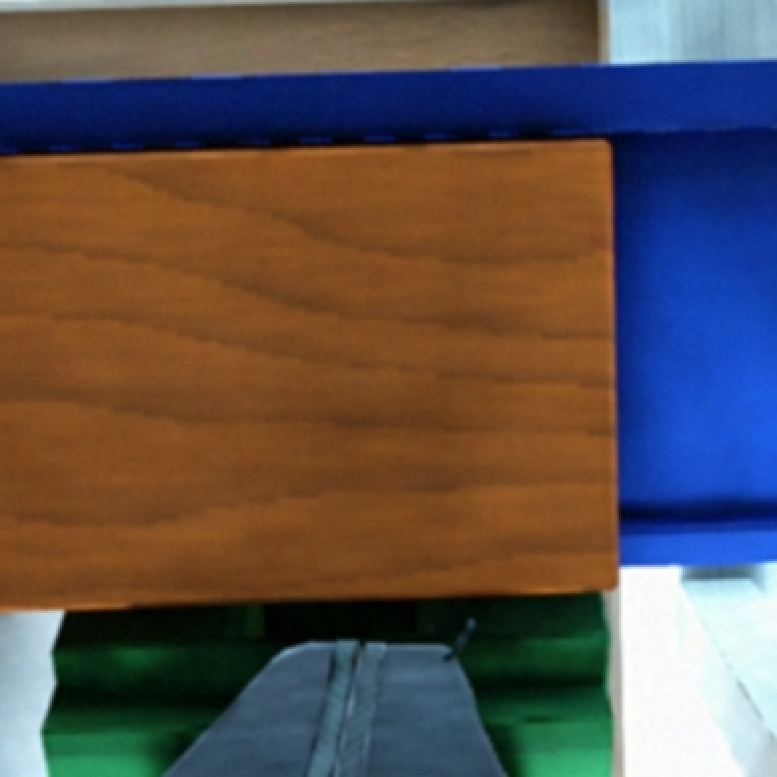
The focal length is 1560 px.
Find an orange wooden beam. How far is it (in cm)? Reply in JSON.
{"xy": [54, 468], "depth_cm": 8.9}
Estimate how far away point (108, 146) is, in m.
0.104
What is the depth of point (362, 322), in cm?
8.8
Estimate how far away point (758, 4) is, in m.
0.239
